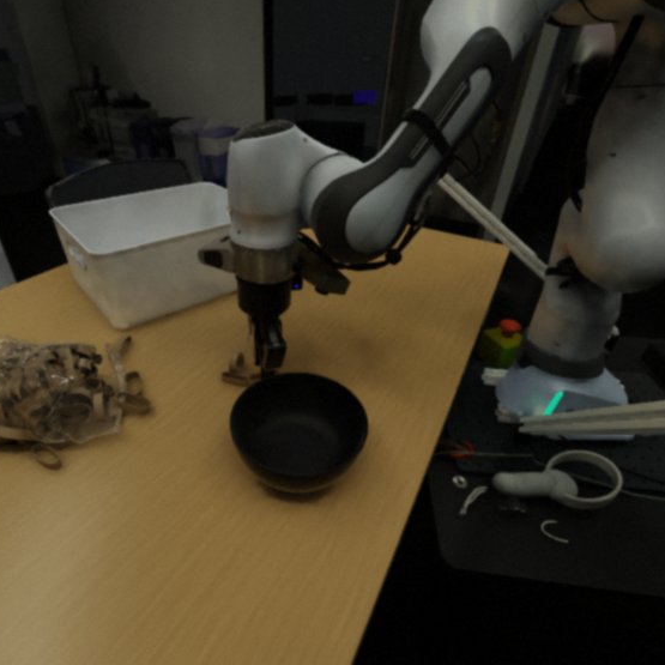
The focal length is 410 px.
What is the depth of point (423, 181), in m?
0.417
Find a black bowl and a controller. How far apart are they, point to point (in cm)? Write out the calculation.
Black bowl: pixel (320, 423), depth: about 57.9 cm
Controller: pixel (552, 484), depth: about 62.1 cm
Gap across the image: about 36.9 cm
Depth gap = 62.1 - 57.9 = 4.2 cm
Total distance = sqrt(gap across the image^2 + depth gap^2) = sqrt(36.9^2 + 4.2^2) = 37.1 cm
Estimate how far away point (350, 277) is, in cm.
97.4
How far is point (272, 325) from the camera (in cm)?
56.5
